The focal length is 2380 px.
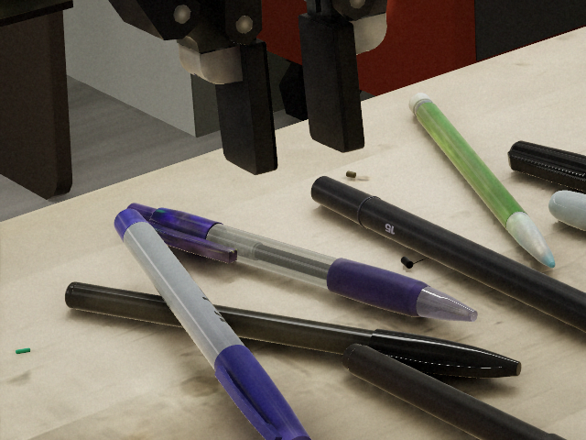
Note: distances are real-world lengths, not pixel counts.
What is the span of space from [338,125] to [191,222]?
4.26 inches

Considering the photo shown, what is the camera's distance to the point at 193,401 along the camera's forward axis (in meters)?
0.684

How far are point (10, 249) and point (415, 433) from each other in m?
0.186

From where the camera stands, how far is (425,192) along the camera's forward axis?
31.88 inches

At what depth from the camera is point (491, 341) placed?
2.319ft

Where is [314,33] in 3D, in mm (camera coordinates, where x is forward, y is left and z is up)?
(677, -6, 53)

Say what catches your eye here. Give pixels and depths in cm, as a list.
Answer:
- long black pen (548,296): 71.2 cm
- marker (140,247): 73.5 cm
- green pen (510,211): 77.1 cm
- purple writing instrument (388,290): 72.1 cm

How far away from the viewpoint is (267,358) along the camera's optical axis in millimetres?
705

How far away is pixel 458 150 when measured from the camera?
820mm

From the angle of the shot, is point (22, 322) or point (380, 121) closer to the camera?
point (22, 322)

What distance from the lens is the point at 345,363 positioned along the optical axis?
690 mm

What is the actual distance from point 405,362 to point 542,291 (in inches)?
2.15

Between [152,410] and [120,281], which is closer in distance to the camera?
[152,410]

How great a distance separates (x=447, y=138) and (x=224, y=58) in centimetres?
19.0

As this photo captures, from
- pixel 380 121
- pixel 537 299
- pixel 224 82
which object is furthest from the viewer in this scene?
pixel 380 121

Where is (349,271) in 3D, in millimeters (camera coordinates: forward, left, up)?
(731, -17, -16)

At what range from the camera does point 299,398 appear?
68.2 cm

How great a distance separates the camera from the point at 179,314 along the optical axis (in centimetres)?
70.5
